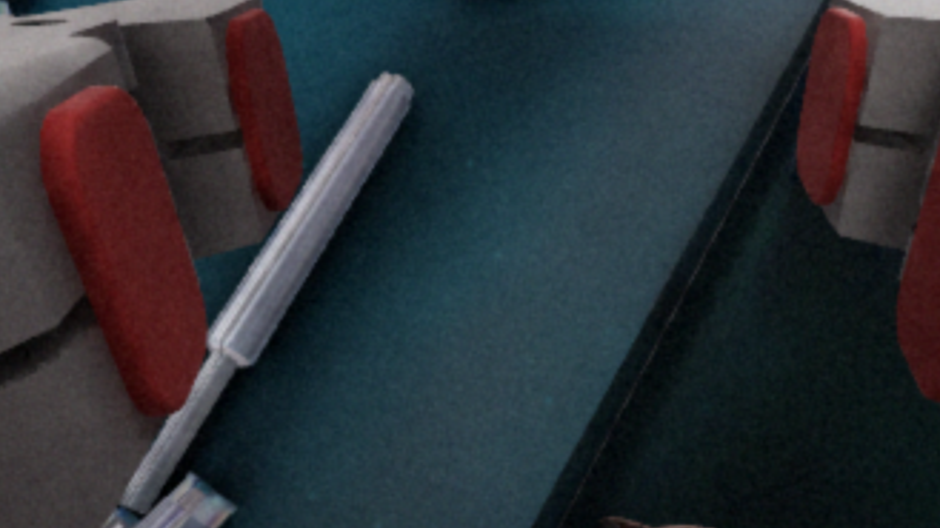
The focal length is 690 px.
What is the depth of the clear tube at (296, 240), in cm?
17.6
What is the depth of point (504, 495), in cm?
16.7
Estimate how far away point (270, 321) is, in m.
0.166
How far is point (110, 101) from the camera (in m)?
0.064
